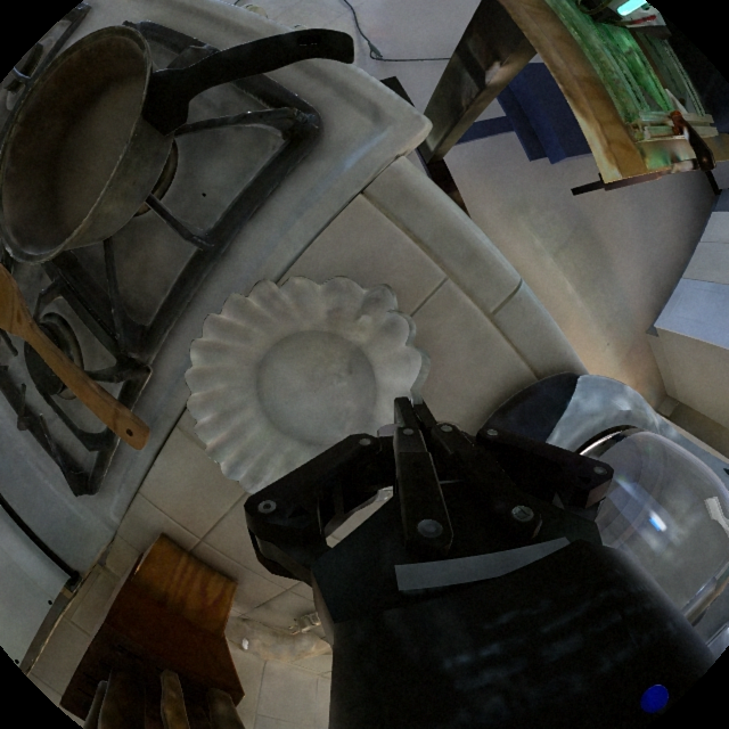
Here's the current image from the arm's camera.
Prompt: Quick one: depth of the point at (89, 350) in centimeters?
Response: ~24.4 cm

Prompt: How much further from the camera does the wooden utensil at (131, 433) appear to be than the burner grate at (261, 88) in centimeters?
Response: ~5.2 cm

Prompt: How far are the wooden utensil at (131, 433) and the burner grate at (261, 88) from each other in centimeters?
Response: ~27.7 cm

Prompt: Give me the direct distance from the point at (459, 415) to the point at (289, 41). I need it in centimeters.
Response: ~25.7 cm

